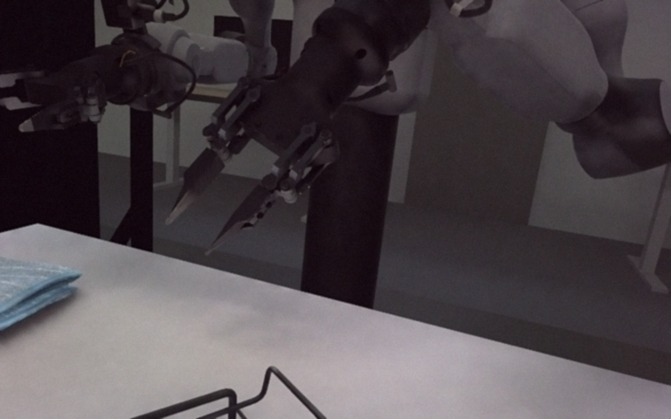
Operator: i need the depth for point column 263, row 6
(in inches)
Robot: 34.1
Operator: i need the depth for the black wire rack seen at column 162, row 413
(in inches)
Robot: 9.1
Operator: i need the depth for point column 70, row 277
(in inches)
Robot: 16.2
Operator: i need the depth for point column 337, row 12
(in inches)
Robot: 13.9
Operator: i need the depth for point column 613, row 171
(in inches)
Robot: 23.0
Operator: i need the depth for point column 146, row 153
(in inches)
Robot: 61.9
